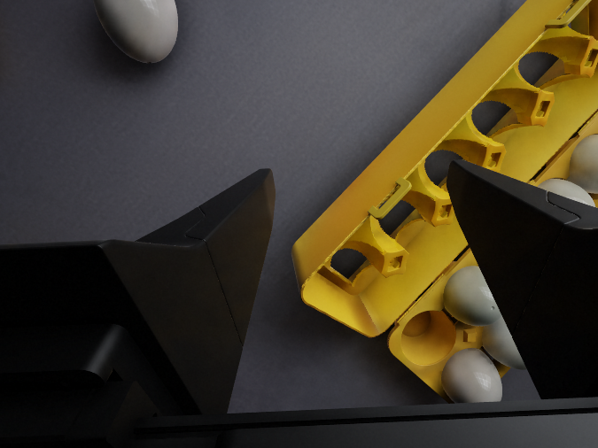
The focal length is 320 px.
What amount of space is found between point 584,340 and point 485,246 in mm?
33

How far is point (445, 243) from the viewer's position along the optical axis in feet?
0.713

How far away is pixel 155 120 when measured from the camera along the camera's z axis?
0.217 metres

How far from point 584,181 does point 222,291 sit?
245 millimetres

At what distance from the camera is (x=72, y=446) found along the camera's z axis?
46 millimetres

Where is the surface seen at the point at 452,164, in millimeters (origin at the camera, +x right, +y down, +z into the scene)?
(53, -21, 101)

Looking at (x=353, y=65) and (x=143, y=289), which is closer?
(x=143, y=289)

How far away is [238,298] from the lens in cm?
8.4

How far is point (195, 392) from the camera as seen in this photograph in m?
0.066

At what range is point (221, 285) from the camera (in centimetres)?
7.4

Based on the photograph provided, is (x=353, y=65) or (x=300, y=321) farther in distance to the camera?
(x=300, y=321)

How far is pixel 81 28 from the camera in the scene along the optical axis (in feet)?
0.679

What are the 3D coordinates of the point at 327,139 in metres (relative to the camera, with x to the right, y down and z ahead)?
(0.022, -0.061, 0.221)

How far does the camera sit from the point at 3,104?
215mm

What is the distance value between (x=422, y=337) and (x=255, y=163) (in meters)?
0.186

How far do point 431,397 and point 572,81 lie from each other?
0.901 feet

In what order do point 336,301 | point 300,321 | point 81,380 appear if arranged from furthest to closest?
point 300,321 → point 336,301 → point 81,380

